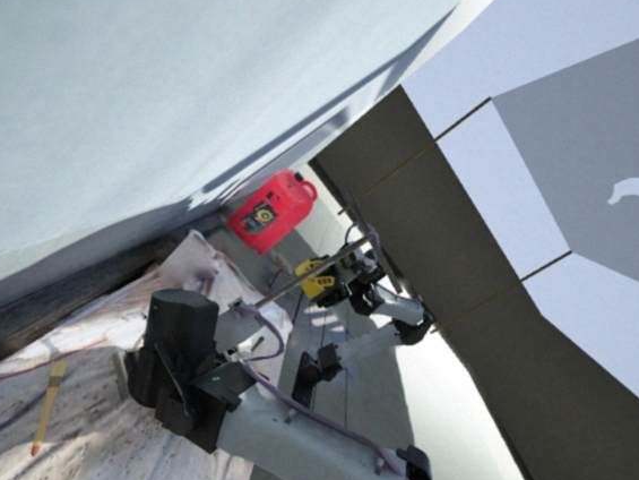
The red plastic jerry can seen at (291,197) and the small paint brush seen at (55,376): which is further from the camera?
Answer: red plastic jerry can
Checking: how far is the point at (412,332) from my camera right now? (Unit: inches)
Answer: 29.5
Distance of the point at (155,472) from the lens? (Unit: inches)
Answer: 17.2
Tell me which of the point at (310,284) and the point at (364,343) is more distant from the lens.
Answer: point at (364,343)
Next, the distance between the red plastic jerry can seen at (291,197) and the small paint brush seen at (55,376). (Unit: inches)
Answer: 30.3
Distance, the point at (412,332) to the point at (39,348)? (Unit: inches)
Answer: 29.7
